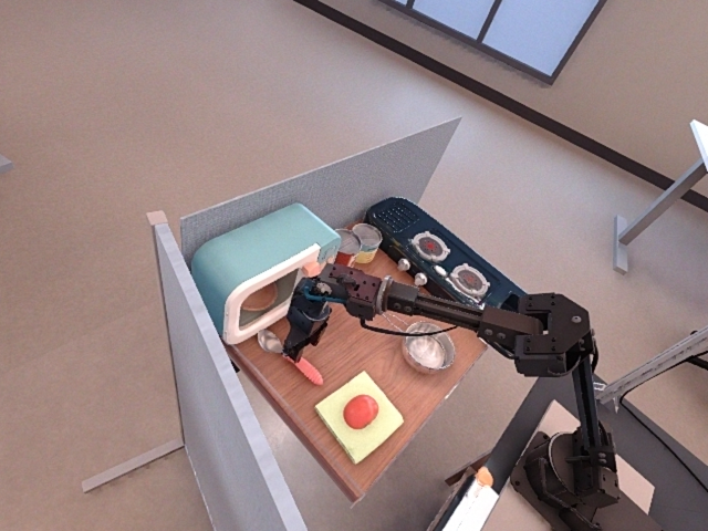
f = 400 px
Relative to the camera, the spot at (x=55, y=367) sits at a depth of 1220 millimeters.
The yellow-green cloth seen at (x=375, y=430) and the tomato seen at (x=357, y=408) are 48 millimeters apart.
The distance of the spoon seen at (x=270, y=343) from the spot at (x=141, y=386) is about 822 millimeters.
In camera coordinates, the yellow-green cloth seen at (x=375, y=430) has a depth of 617 millimeters.
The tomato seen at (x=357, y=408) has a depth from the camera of 606 millimeters.
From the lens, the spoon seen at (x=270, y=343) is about 671 millimeters away.
